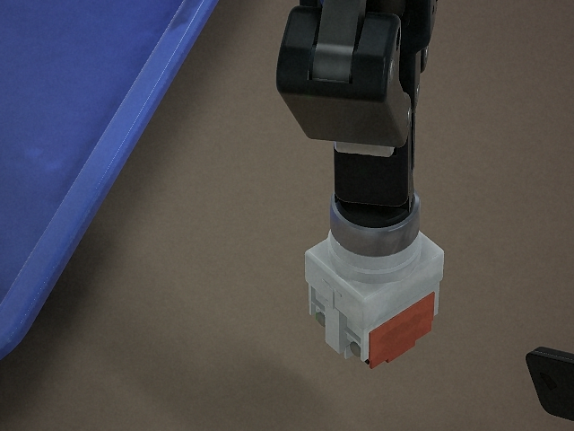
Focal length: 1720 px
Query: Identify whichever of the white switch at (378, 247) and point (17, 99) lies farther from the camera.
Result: point (17, 99)
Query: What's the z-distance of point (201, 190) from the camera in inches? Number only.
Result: 27.2
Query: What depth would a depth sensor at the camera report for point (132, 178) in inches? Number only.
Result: 27.5
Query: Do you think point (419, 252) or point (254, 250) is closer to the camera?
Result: point (419, 252)
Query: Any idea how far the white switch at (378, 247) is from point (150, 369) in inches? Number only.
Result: 5.5
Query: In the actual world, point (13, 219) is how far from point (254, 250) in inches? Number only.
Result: 3.8
